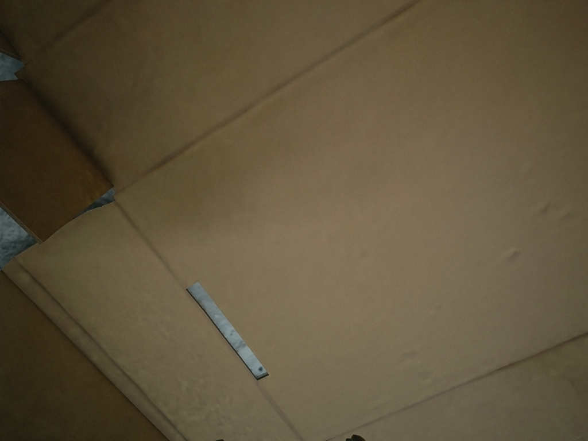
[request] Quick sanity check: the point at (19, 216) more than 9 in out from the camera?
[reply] no
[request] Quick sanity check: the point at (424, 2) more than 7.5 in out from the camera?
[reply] no
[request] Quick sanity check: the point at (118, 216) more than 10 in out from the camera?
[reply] no
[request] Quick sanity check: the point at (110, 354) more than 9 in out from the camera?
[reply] no
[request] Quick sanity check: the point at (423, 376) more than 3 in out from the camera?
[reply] yes
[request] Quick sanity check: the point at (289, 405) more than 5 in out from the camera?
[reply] yes
